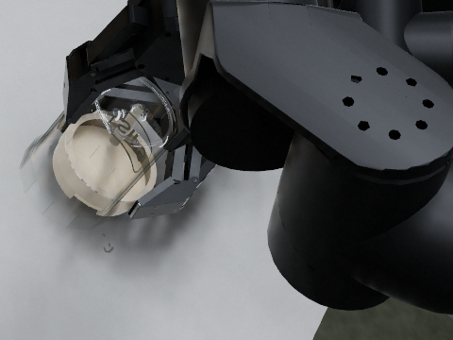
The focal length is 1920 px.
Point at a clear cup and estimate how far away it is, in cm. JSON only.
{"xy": [140, 119], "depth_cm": 130.5}
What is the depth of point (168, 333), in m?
1.521
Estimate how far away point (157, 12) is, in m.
1.224
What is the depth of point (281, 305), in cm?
161.2
